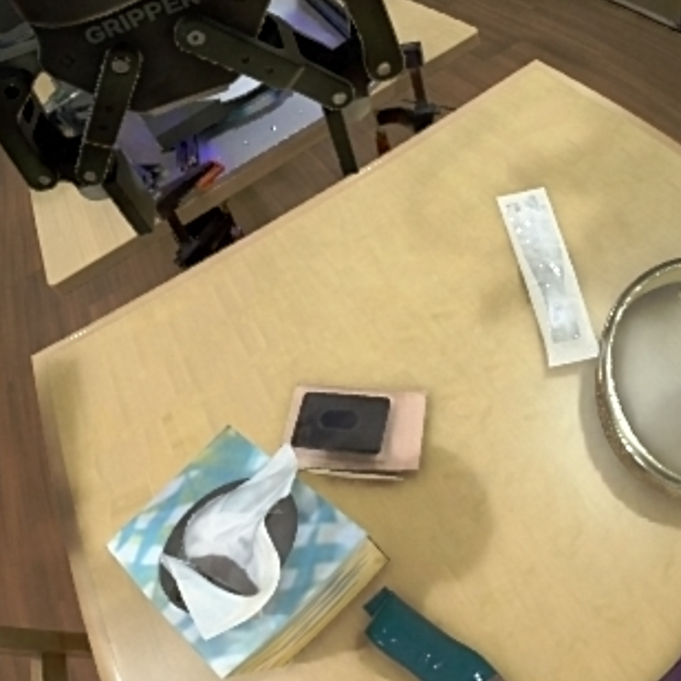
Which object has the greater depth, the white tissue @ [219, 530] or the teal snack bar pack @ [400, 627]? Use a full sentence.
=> Given the white tissue @ [219, 530] and the teal snack bar pack @ [400, 627], the farther one from the lens is the teal snack bar pack.
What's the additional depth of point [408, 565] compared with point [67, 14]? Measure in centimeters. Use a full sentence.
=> Taking point [67, 14] as the reference, point [408, 565] is farther away by 28.6 centimeters.
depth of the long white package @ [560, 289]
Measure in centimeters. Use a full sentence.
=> The camera sees the long white package @ [560, 289] at a depth of 45.6 centimeters.
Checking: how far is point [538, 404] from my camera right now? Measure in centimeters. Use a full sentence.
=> The z-distance from the camera to point [538, 404] is 43.3 centimeters.
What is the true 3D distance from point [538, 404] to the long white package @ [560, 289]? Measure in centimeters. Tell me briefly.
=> Straight-line distance, point [538, 404] to the long white package @ [560, 289]: 10.0 centimeters.
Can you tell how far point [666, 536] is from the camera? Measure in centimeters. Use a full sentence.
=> The depth of point [666, 536] is 35.5 centimeters.
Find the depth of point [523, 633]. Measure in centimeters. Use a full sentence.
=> Point [523, 633] has a depth from the camera of 34.9 centimeters.
